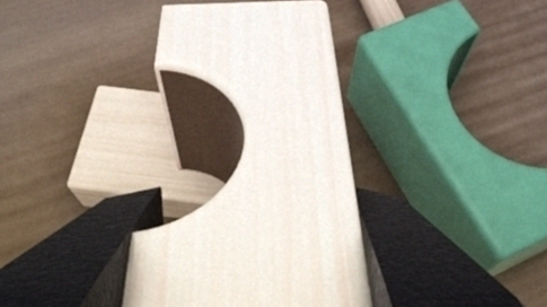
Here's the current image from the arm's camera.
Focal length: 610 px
- You're trying to reach the green arch block seen at x=518, y=220. Move left or right?
- right
- How far forward must the end effector still travel before its fingertips come level with the green arch block seen at x=518, y=220? Don't use digits.
- one inch
